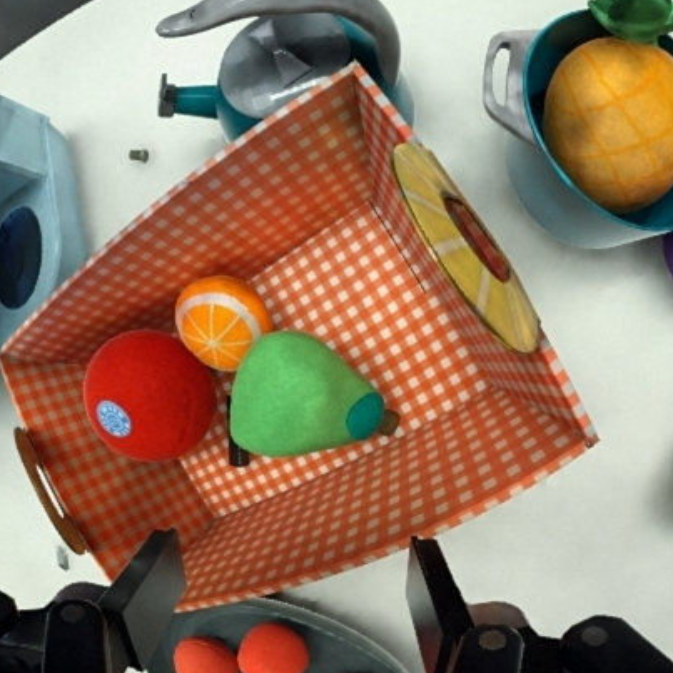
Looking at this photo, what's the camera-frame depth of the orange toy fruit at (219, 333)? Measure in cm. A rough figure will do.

The camera is 21 centimetres from the orange toy fruit at (219, 333).

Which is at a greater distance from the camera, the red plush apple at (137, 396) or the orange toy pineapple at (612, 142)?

It's the red plush apple.

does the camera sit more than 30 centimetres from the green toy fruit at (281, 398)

nope

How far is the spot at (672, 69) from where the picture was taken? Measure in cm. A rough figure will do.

Depth: 11 centimetres.

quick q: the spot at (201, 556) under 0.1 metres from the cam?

nope

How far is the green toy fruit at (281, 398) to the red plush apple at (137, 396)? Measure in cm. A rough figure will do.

I'd say 8 centimetres.

